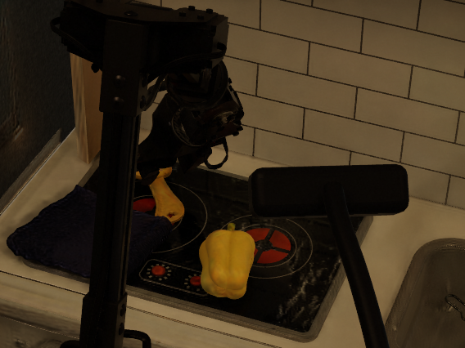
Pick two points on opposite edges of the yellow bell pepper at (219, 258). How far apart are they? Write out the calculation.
Real span ~ 4.7 cm
Edge pixels: (199, 256), (252, 263)
Span in pixels = sqrt((252 - 199)**2 + (263 - 256)**2) = 53 px
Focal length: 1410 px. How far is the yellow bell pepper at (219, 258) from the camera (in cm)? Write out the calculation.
Depth = focal length * real span / span in pixels = 1410 * 4.7 / 53 = 125.0 cm
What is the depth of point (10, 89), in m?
1.596
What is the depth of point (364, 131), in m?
1.346
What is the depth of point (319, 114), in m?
1.351
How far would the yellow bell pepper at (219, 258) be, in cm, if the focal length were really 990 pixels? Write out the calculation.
Depth = focal length * real span / span in pixels = 990 * 4.7 / 53 = 87.8 cm
